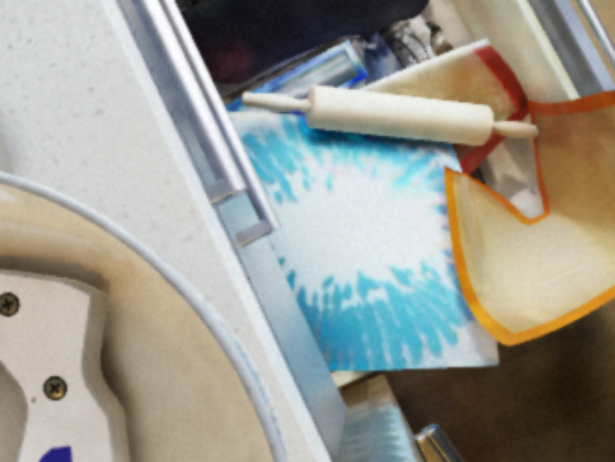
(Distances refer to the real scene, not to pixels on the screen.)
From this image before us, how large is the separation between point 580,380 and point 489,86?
1.794 ft

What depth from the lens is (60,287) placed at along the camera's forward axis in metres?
0.181

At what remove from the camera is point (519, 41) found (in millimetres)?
936

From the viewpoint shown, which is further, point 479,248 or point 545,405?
point 545,405

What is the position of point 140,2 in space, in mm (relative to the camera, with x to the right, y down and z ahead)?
(-101, -135, 387)

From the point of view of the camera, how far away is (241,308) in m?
0.279

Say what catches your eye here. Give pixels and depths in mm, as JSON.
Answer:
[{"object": "rolling pin", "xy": [355, 107], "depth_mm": 886}, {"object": "knife sharpener", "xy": [81, 416], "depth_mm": 176}]

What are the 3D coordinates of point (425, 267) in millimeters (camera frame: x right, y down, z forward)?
(159, 52, 848)

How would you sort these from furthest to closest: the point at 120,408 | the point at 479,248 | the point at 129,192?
the point at 479,248 > the point at 129,192 > the point at 120,408

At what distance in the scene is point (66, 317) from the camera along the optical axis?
0.589 feet

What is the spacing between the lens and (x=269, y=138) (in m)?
0.918

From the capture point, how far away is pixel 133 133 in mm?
296

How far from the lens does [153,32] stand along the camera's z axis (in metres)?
0.383

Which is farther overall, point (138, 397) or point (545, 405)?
point (545, 405)

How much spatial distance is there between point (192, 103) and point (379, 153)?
1.924 feet

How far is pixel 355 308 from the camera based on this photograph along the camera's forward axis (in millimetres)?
838

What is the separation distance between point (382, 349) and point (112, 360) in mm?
652

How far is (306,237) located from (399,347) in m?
0.199
